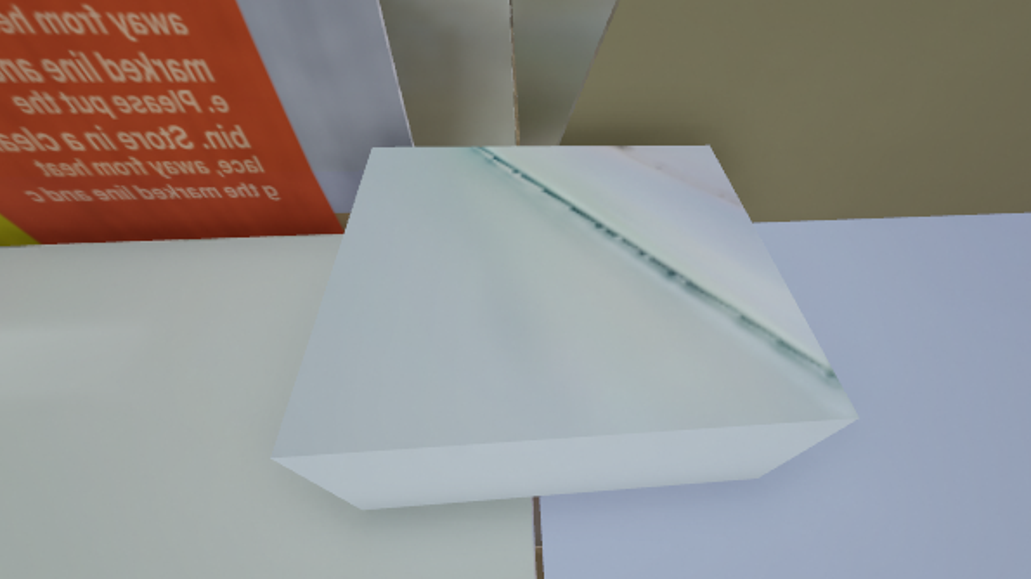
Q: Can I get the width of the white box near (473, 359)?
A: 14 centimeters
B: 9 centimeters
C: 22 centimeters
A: B
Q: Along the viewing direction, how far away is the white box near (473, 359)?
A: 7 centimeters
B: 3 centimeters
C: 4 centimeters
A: A
